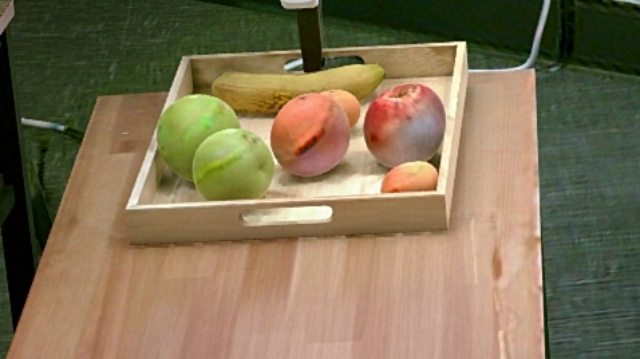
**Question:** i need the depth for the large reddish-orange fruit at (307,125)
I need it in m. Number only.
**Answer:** 3.09

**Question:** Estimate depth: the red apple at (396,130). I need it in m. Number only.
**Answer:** 3.09

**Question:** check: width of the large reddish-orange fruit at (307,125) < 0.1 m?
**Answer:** yes

